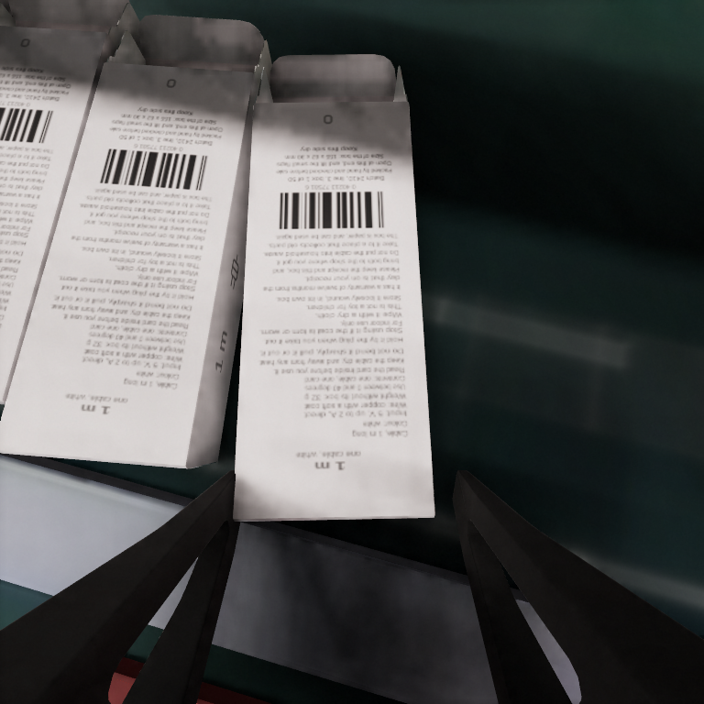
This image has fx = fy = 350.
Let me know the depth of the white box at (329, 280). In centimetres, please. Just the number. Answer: 12.4
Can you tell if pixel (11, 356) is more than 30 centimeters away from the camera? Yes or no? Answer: No
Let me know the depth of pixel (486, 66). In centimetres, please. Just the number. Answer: 18.1
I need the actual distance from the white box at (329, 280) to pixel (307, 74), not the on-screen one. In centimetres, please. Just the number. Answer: 11.0
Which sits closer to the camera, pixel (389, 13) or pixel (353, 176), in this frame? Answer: pixel (353, 176)
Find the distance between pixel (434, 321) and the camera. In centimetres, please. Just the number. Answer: 15.1
